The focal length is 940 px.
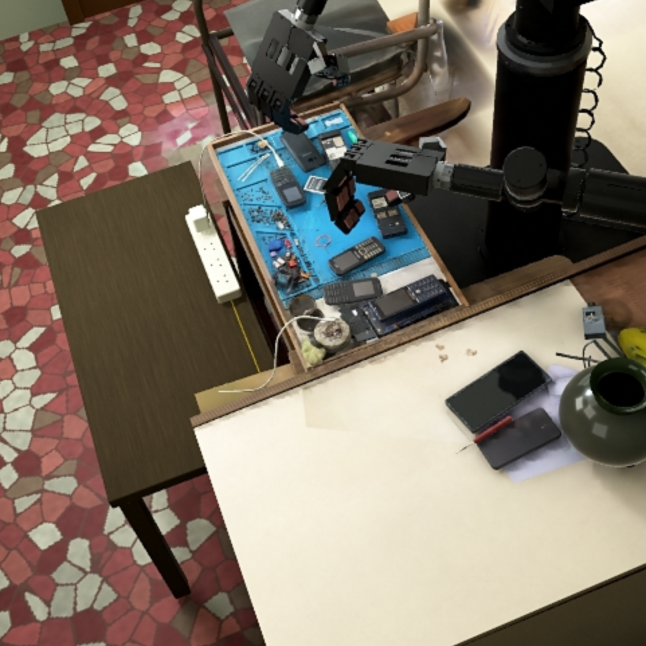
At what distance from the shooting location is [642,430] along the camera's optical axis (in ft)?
4.591

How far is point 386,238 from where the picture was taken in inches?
71.58

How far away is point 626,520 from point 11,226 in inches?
87.45

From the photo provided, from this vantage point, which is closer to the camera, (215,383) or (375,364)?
(375,364)

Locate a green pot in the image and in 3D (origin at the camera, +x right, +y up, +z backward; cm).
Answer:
(595, 403), at (40.9, -12.1, -141.7)

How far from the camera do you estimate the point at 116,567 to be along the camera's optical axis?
229.2 cm

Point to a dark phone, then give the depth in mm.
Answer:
(536, 433), 1531 mm

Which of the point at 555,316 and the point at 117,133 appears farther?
the point at 117,133

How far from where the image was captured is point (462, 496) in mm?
1498

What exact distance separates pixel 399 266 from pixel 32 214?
1.668 metres

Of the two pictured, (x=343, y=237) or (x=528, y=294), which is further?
(x=343, y=237)

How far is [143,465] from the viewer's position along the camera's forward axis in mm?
1807

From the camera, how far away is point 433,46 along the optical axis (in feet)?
8.166

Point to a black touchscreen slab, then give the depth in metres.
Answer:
(481, 412), 1.559 metres

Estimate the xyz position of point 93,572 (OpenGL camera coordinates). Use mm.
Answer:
(-559, -608, -2289)

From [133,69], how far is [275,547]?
2.396m

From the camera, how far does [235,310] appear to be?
200.0 centimetres

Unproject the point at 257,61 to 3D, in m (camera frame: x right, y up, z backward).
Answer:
(-0.126, 0.502, -1.781)

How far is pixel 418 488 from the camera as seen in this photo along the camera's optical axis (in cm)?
151.4

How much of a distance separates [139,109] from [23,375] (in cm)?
111.6
